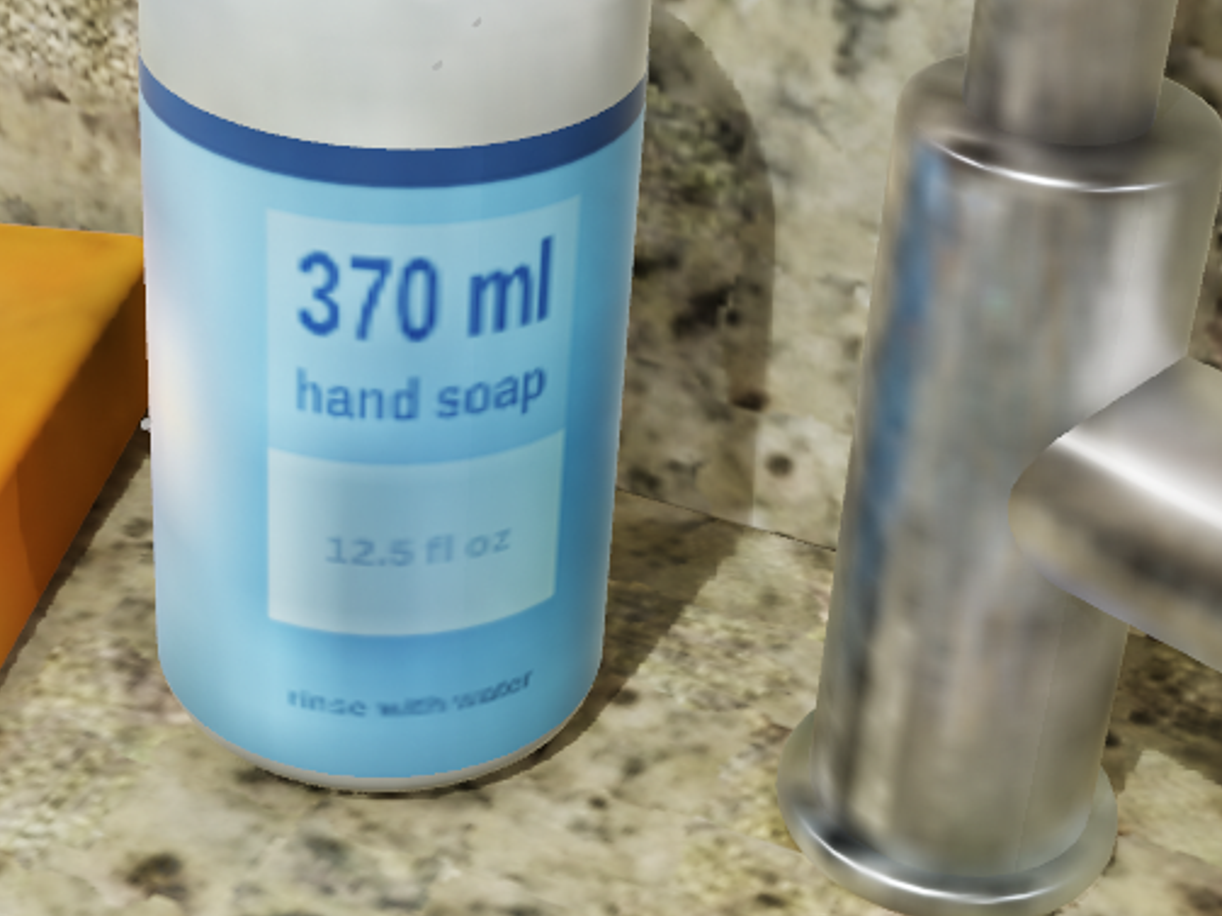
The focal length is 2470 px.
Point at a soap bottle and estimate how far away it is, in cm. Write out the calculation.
Position in the image: (389, 100)
Edge pixels: (139, 97), (645, 97)
Size in pixels = 645 − 139 = 506 px
Physical size ≈ 6.2 cm
Depth = focal length × physical size / size in pixels = 2470 × 6.2 / 506 = 30.3 cm
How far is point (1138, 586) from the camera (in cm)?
28.3
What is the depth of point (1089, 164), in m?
0.275
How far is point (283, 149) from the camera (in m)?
0.286
